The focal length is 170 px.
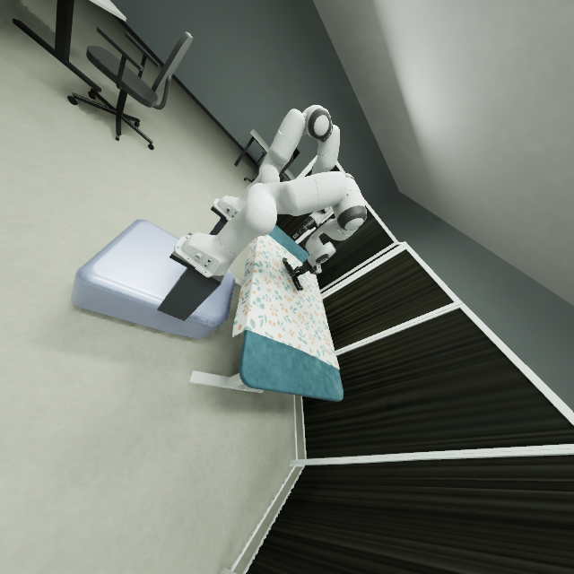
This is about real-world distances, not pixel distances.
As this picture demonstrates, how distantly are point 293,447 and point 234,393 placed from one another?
2.224 feet

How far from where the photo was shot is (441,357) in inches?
39.34

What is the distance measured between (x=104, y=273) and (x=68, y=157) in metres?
1.340

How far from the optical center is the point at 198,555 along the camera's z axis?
777 millimetres

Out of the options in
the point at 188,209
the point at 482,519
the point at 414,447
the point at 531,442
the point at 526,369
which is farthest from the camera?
the point at 188,209

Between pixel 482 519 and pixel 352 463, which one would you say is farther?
pixel 352 463

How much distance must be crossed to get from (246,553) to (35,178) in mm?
2496

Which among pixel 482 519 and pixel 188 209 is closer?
pixel 482 519

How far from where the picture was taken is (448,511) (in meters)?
0.626

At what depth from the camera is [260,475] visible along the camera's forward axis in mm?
1110

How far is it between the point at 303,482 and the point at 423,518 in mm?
687

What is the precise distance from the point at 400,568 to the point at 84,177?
270.5 centimetres

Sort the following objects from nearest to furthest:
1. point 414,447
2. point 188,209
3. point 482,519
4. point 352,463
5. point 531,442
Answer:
point 482,519 < point 531,442 < point 414,447 < point 352,463 < point 188,209

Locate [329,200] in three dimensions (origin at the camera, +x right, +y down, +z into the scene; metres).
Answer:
(0.138, -0.281, 0.557)

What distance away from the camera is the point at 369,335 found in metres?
1.368

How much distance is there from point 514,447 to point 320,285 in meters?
1.773

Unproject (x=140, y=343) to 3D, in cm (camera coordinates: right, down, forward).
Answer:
(-87.7, 34.1, 102.6)

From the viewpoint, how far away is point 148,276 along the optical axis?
3.045ft

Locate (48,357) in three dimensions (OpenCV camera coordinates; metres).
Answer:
(-1.069, 0.316, 0.769)

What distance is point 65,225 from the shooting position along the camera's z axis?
1.067 metres

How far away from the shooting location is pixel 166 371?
1.045 m

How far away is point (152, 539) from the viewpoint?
2.346 ft

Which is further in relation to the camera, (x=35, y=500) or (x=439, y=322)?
(x=439, y=322)
